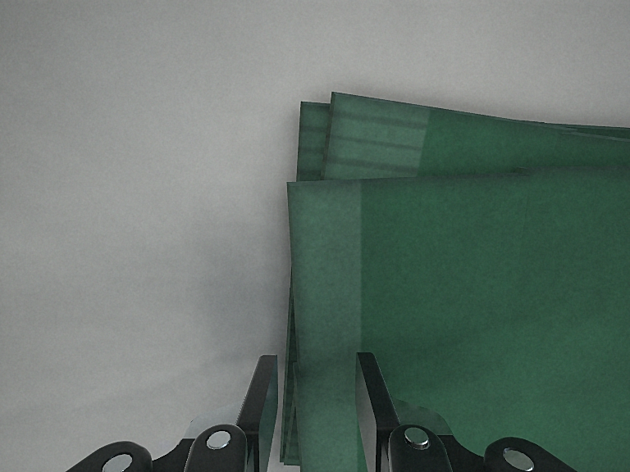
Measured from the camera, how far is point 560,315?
11.8cm

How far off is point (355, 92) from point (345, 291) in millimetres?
70

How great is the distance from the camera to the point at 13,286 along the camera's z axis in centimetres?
11.9

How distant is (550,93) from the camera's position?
112 mm

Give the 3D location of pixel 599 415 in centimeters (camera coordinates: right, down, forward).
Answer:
(12.0, 7.5, 13.1)

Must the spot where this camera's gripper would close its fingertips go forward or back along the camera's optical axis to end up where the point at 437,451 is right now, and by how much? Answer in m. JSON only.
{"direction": "back", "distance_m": 0.049}

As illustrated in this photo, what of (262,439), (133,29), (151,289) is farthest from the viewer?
(151,289)

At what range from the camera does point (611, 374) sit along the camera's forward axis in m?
0.13

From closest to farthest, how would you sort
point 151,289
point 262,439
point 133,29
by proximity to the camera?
point 262,439
point 133,29
point 151,289

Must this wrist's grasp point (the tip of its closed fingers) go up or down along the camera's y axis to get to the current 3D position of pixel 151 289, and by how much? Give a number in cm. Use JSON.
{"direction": "up", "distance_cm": 3.1}

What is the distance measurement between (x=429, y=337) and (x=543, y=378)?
0.05 m

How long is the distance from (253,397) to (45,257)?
0.10 meters

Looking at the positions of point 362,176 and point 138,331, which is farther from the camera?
point 138,331

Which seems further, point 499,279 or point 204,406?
point 204,406

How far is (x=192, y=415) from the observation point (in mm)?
137

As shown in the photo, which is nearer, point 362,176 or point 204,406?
point 362,176

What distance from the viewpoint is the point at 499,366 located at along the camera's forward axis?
12.3 centimetres

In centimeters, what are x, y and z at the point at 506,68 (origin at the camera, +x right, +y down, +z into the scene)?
(6.7, -5.8, 10.9)

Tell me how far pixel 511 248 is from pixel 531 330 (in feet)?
0.12

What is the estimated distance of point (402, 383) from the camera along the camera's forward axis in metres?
0.12

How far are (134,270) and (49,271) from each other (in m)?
0.03

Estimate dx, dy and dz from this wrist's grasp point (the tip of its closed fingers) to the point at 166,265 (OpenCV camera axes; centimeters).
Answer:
(-5.8, -4.1, 0.6)

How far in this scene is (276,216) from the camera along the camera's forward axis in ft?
0.39

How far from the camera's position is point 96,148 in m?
0.11

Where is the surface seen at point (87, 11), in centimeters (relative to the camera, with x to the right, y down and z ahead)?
(-7.2, -7.1, 9.8)

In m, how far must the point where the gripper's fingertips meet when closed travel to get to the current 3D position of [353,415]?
0.03

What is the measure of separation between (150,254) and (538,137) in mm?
145
